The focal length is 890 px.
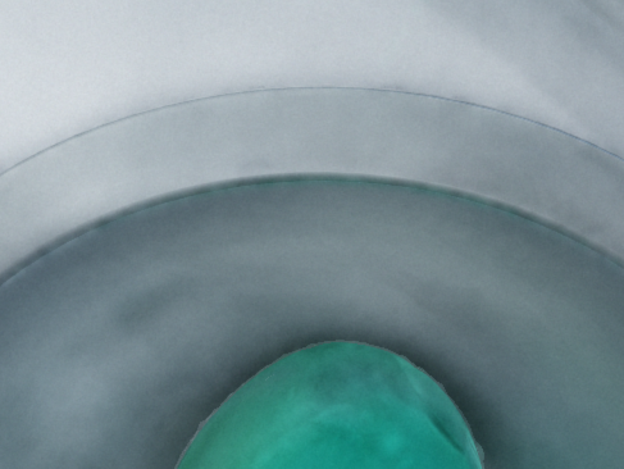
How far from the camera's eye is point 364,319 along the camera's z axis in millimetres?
178

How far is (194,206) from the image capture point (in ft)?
0.450

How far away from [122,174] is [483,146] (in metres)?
0.045

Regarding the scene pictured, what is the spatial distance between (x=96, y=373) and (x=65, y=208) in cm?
6.4

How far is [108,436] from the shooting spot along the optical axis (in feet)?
0.583

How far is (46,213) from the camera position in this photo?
114 millimetres

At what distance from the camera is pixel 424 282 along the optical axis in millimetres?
167

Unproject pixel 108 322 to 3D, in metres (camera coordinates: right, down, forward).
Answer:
(-0.037, 0.016, 0.162)

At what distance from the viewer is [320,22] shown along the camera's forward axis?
0.360 feet

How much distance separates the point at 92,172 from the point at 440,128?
0.043 metres

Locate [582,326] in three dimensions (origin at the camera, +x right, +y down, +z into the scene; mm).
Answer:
(47, 16, 154)

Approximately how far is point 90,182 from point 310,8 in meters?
0.035

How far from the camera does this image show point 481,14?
0.358ft

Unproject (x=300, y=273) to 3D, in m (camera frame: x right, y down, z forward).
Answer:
(-0.002, 0.008, 0.169)

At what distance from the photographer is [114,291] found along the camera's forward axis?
0.156 m

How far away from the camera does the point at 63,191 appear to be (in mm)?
113
